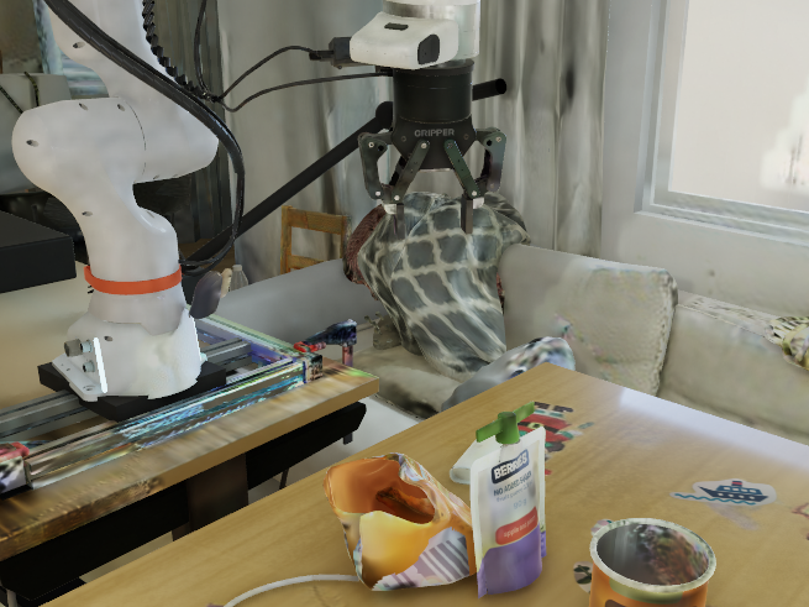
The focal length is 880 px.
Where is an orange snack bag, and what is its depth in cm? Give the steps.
Location: (402, 549)
Edges: (386, 453), (417, 587)
Size in the image = sqrt((417 - 386)**2 + (587 - 453)**2) = 138 px
True size ~ 9.7 cm
Depth = focal length * true size / size in the image = 880 * 9.7 / 138 = 61.9 cm
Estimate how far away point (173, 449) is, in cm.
117.2
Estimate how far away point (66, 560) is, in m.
1.06
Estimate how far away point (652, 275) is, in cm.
220.4
